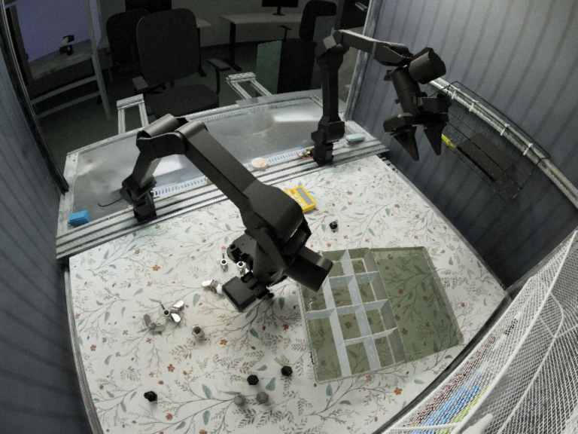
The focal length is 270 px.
Which is the far one, the surface at (437, 182) or the surface at (187, 27)?
surface at (187, 27)

If I drew a straight line from the surface at (497, 28) to the surface at (473, 268), how long would it be (centimeters)?
72.2

What's the camera depth reading for the surface at (497, 28) (centimeters)?
47.4

